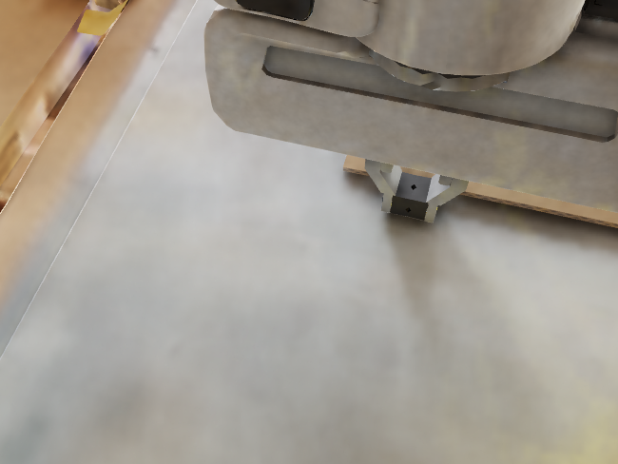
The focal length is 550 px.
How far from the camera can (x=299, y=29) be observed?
20.0cm

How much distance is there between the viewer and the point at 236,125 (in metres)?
0.26

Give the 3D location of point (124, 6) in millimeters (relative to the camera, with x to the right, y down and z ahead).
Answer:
(-130, -160, 392)

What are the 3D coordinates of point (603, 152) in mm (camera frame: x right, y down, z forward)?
(116, -31, 212)

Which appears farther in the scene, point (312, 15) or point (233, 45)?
point (233, 45)

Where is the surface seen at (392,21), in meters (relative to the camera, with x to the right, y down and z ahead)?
(0.026, -0.066, 0.172)

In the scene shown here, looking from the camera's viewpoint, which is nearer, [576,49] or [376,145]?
[576,49]

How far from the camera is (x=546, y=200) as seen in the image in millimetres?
289

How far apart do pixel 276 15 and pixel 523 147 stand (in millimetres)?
112

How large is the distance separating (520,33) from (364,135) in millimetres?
89

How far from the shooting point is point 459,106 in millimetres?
220

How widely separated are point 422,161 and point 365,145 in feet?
0.09

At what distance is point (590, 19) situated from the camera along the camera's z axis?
0.19 meters

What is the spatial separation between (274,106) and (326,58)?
0.04m

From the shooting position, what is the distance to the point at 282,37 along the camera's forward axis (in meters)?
0.21

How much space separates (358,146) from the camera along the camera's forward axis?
0.820 feet

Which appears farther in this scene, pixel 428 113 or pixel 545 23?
pixel 428 113

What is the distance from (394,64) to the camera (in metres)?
0.20

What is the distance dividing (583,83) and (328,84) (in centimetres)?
9.8

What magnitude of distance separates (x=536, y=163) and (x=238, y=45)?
13.2 centimetres

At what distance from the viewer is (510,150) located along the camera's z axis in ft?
0.74

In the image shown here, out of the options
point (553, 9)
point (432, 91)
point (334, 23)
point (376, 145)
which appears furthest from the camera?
point (376, 145)

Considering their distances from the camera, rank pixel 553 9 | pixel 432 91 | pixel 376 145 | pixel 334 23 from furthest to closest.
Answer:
pixel 376 145, pixel 432 91, pixel 334 23, pixel 553 9
